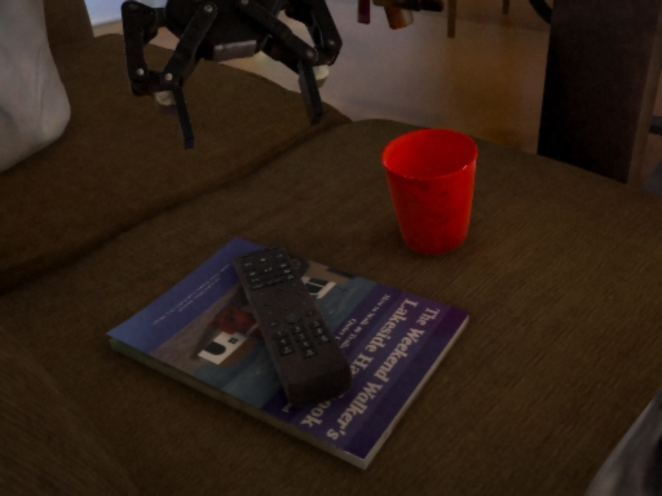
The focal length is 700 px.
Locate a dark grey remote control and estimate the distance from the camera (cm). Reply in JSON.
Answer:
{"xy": [303, 344], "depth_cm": 47.5}

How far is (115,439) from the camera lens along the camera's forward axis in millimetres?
463

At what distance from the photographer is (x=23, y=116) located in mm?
752

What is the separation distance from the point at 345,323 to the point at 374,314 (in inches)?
0.91

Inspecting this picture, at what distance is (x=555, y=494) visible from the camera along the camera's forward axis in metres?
0.41

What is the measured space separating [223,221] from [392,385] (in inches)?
11.06

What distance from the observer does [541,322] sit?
20.22 inches

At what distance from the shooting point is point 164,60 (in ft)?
3.47

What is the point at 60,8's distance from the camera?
3.707ft

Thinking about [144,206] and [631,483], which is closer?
[631,483]

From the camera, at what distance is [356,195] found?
68.3cm

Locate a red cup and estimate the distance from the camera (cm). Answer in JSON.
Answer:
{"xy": [427, 194], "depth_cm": 54.2}

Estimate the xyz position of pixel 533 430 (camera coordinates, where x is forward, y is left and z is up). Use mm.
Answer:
(441, -127, -115)

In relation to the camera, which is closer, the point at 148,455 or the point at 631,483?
the point at 631,483

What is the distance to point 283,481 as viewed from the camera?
424 millimetres

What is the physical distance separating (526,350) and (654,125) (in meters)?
1.43

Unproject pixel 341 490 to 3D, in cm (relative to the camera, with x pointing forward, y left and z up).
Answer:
(41.6, -0.7, -14.3)

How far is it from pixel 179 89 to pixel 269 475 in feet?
0.85
